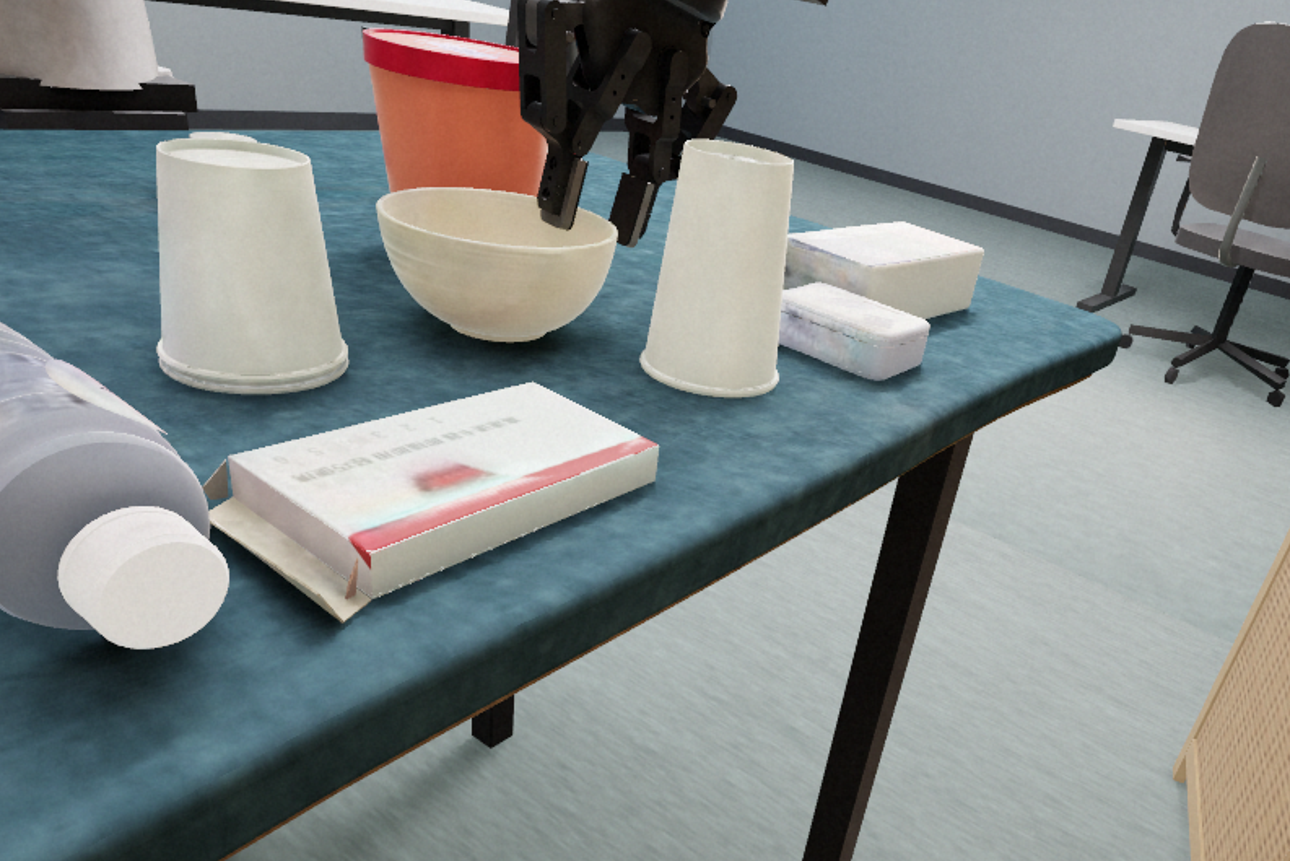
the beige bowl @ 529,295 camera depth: 47.2 cm.
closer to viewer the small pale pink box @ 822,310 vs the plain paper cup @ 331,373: The plain paper cup.
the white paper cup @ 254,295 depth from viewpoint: 39.2 cm.
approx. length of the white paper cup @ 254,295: 10.5 cm.
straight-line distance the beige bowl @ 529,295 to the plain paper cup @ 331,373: 9.9 cm.
